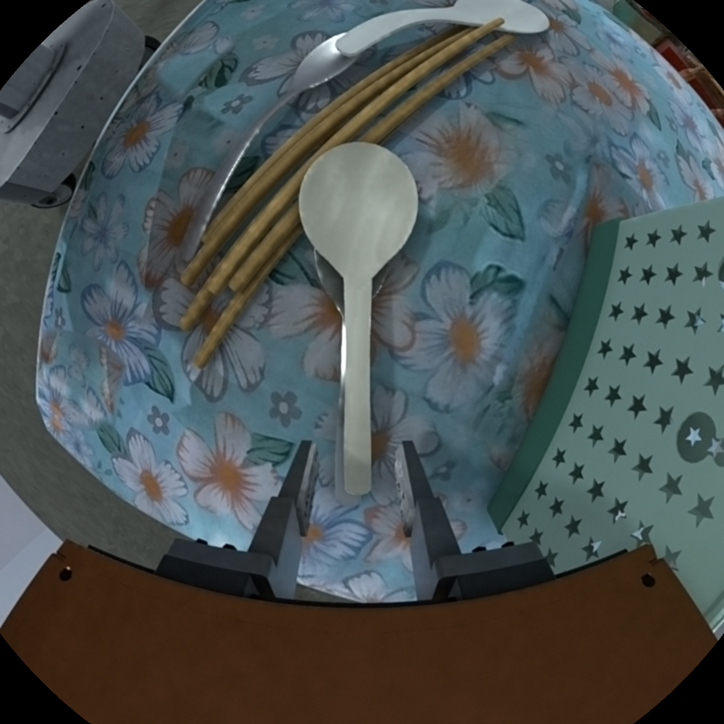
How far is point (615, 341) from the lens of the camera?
0.111 meters

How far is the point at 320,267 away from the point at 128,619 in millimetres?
146

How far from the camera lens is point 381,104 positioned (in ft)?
0.375

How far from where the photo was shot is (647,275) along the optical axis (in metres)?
0.132

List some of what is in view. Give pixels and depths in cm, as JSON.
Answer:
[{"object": "beige spoon", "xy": [363, 182], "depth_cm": 12.4}, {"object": "chopstick", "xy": [245, 246], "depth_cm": 13.2}, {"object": "steel spoon", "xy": [333, 62], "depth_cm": 12.2}, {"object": "large white spoon", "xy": [357, 43], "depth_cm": 10.4}]

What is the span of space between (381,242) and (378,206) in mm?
18

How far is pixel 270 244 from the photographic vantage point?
133 mm

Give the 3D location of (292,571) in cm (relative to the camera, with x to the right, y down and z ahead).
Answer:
(-2.1, 6.3, 7.8)

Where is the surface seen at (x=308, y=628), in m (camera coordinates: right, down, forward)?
(-0.010, 0.048, 0.041)

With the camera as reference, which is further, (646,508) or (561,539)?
(561,539)

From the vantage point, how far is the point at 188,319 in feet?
0.478

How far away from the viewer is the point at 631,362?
0.098 m

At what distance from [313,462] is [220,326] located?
0.276 feet

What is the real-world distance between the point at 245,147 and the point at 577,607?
0.671 feet

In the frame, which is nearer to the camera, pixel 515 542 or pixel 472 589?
pixel 472 589

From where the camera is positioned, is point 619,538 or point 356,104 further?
point 356,104

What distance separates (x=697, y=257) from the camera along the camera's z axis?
0.212ft

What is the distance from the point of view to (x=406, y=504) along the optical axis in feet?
0.310
